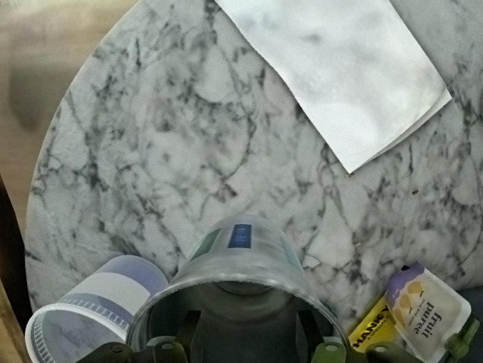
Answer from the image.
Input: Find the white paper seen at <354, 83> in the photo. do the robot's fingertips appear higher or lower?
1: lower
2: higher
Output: 1
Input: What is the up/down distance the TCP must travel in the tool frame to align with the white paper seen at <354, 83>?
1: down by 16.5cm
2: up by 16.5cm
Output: 2
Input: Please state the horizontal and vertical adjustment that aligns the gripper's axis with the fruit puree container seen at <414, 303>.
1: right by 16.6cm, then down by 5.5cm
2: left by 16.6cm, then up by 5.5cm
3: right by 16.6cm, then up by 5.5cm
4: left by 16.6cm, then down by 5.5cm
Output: 1
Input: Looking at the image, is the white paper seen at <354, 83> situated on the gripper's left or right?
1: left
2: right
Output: 2
